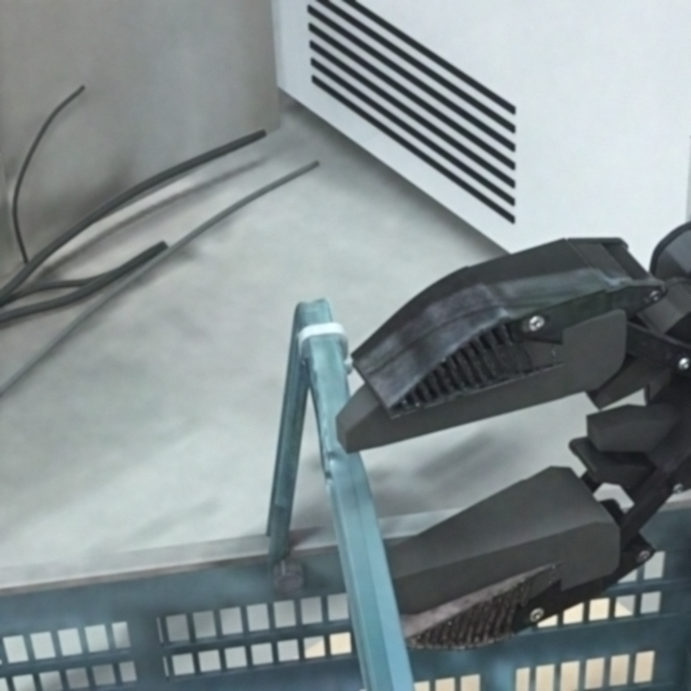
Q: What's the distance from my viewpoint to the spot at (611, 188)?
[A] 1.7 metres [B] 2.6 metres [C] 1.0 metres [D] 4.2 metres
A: [A]
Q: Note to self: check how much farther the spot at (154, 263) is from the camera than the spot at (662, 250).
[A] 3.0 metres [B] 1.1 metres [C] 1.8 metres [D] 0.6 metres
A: [B]
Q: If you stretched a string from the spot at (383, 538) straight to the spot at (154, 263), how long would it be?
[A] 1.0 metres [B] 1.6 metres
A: [A]
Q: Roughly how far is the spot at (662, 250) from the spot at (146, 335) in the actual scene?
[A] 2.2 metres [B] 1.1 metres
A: [B]
